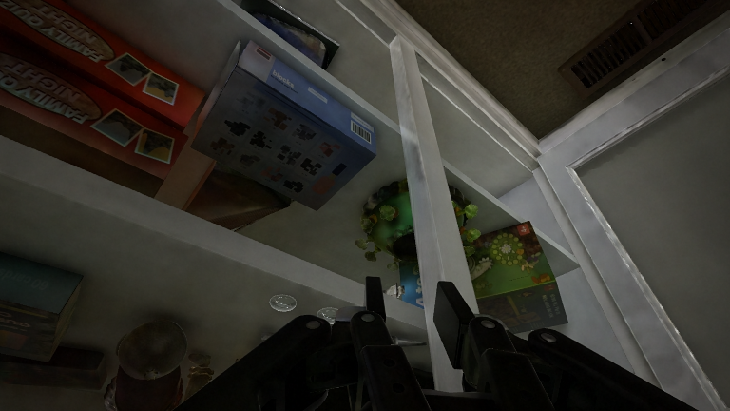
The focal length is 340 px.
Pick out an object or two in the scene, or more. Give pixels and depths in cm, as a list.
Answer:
- blue box (241,110): 38.7 cm

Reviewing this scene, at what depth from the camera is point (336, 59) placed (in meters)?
0.700

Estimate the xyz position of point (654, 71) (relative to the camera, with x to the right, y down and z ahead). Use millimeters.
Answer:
(683, -315, 807)

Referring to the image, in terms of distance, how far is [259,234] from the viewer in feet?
2.163

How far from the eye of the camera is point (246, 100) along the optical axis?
37.8cm

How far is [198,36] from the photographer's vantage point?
0.389 meters

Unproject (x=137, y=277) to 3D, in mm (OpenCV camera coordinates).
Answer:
(-152, 48, 228)

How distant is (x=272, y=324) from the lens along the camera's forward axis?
28.4 cm

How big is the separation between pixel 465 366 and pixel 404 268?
1.922ft

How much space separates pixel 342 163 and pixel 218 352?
25.6cm

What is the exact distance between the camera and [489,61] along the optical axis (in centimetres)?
81.9

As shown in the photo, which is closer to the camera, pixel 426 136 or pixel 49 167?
pixel 49 167

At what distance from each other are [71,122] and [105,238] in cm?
19.1

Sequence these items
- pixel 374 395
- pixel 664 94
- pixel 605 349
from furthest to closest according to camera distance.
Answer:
pixel 664 94 → pixel 605 349 → pixel 374 395

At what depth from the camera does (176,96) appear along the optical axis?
401 millimetres

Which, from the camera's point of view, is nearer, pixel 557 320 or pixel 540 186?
pixel 557 320

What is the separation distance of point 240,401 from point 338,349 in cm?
3.8

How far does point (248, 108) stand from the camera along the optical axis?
38.6 cm
